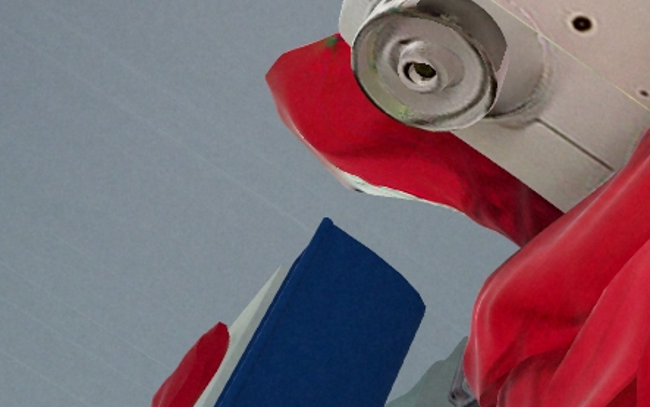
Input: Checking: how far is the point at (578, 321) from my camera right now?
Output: 480 mm
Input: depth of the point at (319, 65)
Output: 711 mm
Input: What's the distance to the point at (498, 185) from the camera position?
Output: 724 mm
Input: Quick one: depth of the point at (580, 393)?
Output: 434 mm
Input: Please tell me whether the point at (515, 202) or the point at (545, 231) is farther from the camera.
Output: the point at (515, 202)
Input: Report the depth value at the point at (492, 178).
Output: 724 mm
